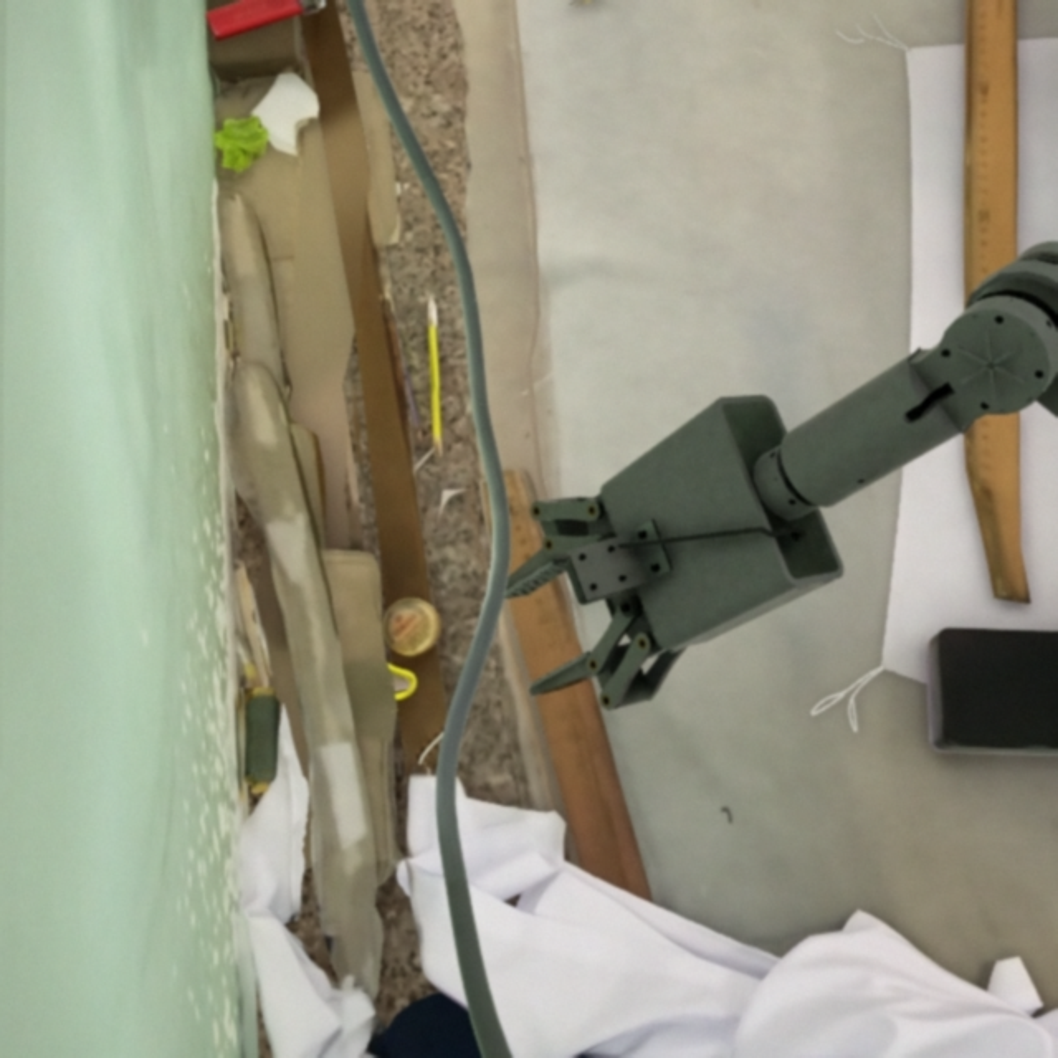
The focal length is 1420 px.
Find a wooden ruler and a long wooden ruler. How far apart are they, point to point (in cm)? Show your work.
Wooden ruler: at (612, 855), depth ≈ 86.1 cm
Long wooden ruler: at (999, 157), depth ≈ 99.2 cm
Difference across the image ≈ 53.7 cm
Depth difference = 99.2 − 86.1 = 13.1 cm
Distance = √(difference across the image² + depth difference²) = √(53.7² + 13.1²) = 55.3 cm
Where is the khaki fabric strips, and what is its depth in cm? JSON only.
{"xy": [326, 696], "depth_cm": 86.3}
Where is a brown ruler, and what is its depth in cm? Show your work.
Position in the image: (343, 104)
Edge pixels: (350, 306), (393, 300)
Size in pixels = √((393 − 350)² + (306 − 300)²) = 43 px
Actual size ≈ 2.9 cm
Depth = focal length × actual size / size in pixels = 1420 × 2.9 / 43 = 95.8 cm
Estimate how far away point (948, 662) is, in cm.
86.3
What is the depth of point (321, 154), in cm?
100.2
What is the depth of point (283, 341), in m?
0.96
